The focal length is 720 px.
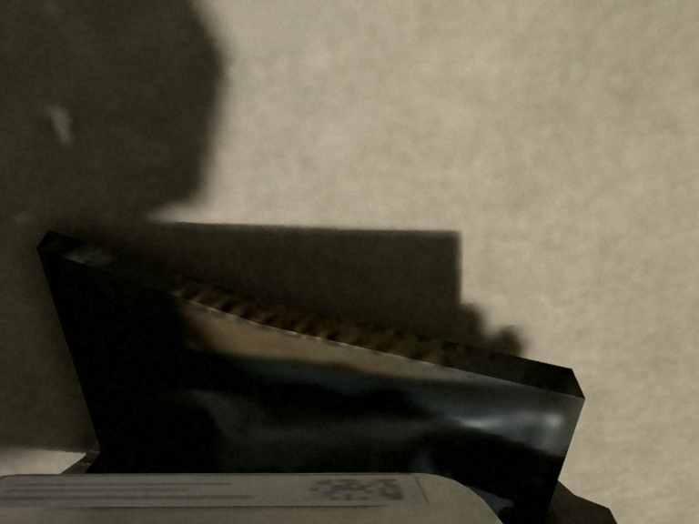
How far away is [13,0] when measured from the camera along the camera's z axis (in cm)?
12.2

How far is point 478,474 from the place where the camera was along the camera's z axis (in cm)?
13.2

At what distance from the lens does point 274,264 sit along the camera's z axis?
151 millimetres

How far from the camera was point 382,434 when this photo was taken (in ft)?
0.43

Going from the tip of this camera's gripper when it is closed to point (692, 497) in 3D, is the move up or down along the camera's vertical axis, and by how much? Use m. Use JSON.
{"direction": "down", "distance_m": 0.019}

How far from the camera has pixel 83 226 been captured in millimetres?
145

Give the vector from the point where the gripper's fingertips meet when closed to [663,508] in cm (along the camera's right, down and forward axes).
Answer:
(9.4, 2.3, 1.2)

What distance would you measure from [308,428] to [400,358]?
0.03 m

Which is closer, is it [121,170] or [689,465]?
[121,170]

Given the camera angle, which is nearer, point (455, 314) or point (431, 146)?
point (431, 146)

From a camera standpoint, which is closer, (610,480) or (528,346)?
(528,346)

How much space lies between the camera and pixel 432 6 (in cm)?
12.5

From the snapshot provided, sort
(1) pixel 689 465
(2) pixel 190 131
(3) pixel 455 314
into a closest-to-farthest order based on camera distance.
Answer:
(2) pixel 190 131
(3) pixel 455 314
(1) pixel 689 465

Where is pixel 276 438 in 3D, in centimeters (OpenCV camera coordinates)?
(-1.4, 3.4, 14.1)

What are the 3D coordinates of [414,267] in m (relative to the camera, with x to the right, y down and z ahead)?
(0.014, 0.001, 0.153)

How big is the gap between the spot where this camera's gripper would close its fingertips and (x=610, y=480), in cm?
7.9

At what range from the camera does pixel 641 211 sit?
14.7 cm

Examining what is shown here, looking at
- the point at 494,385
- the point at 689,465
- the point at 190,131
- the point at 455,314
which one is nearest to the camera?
the point at 494,385

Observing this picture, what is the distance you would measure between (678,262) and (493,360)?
0.205 ft

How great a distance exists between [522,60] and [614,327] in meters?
0.07

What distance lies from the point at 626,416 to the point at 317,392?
3.51 inches

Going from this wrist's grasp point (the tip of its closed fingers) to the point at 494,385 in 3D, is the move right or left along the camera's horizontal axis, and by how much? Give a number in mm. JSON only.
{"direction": "right", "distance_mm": 32}

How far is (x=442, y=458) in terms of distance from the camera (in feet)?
0.43

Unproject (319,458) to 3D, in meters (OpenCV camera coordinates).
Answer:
(-0.006, 0.038, 0.141)

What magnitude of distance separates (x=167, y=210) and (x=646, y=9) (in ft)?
0.31

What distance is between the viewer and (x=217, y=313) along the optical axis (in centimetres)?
12.3

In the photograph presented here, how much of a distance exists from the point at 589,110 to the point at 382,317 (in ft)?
0.20
